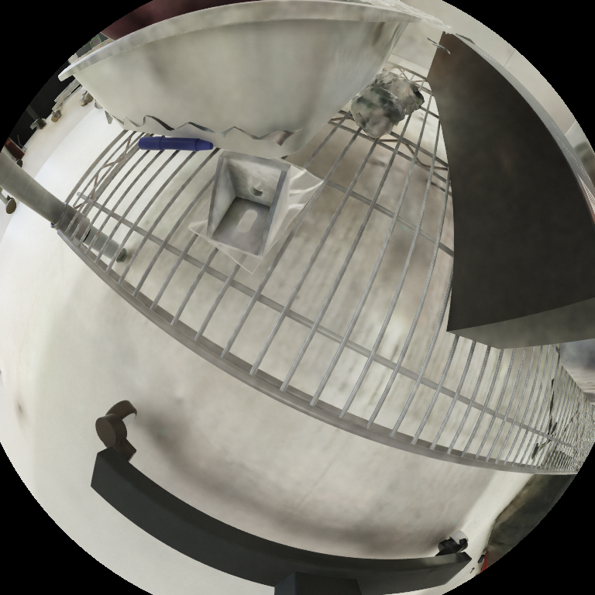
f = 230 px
**Where along the depth axis is the blue pen at pixel <163, 144>, counting from the camera? Measure in cm.**
14.8

**Determine whether the off-white container at pixel <196, 65> is located at a distance greater than 4.8 cm from the camera.**
Yep.

**Estimate how far the long black box at pixel <499, 280> lies from the off-white container at pixel <196, 65> in the physical scene. Measure in cm.**
20.0

**Guess how far the long black box at pixel <499, 280> is from the lens. Measure in cm.**
8.9

